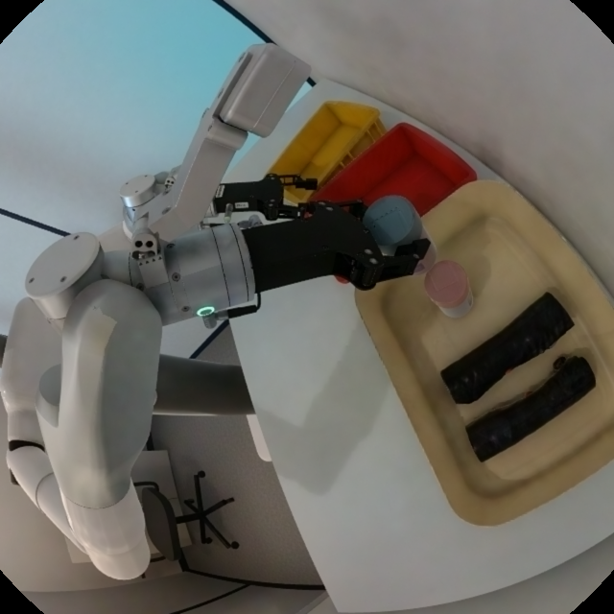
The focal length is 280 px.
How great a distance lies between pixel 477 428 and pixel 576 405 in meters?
0.136

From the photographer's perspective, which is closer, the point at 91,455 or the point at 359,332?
the point at 91,455

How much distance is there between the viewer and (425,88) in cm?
30.2

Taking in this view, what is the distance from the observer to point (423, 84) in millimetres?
296

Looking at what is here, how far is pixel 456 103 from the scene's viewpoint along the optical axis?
26.8 centimetres

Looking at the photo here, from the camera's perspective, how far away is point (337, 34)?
331 mm

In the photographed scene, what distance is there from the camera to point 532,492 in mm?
182

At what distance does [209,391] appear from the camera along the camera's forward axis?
2.329 ft

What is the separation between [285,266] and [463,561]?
44.1 cm

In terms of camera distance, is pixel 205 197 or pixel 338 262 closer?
pixel 205 197

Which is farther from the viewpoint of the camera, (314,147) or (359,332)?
(314,147)

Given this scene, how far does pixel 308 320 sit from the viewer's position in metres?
0.491

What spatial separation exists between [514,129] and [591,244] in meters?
0.160

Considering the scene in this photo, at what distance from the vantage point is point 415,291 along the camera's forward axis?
1.231ft

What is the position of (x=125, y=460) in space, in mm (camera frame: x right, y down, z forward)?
(-128, 109, 146)

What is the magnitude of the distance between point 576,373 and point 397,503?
287 millimetres

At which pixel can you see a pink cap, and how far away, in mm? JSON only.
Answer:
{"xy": [456, 290], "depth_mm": 264}

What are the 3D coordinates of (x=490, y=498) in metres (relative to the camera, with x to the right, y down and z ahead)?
(0.223, 0.232, 0.229)

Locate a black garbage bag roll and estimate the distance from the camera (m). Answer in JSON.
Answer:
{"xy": [515, 415], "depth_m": 0.223}
